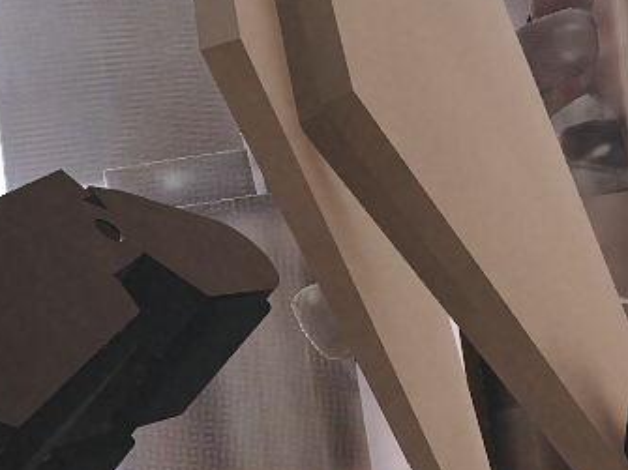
Given the spot at column 134, row 294 and the spot at column 480, row 90, return the one closer to the camera.
=> The spot at column 134, row 294 is closer to the camera.
Tell me the distance between the camera and the spot at column 53, row 455.
=> Its depth is about 17.9 cm.
Work out how far the spot at column 51, row 257 is from the camera's viewpoint.
=> Maybe 14.6 cm.
